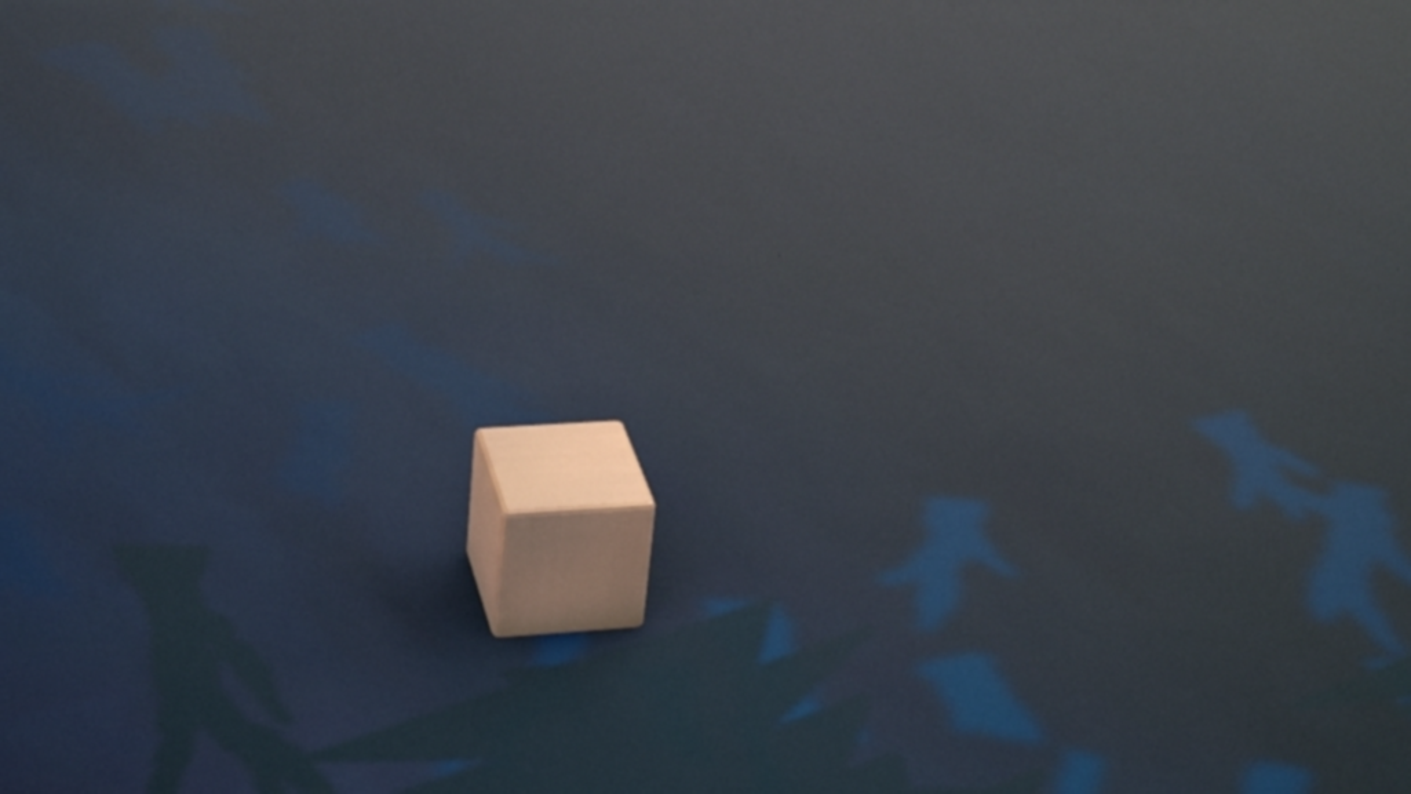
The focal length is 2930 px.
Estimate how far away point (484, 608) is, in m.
0.377
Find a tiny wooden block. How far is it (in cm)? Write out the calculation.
Pixel: (573, 539)
Endpoints: (555, 424), (566, 632)
Size in pixels = √((566 - 555)² + (632 - 424)²) = 208 px
Real size ≈ 2.7 cm
Depth = focal length × real size / size in pixels = 2930 × 2.7 / 208 = 38.0 cm
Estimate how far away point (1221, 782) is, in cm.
36.1
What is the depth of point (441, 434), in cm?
41.0
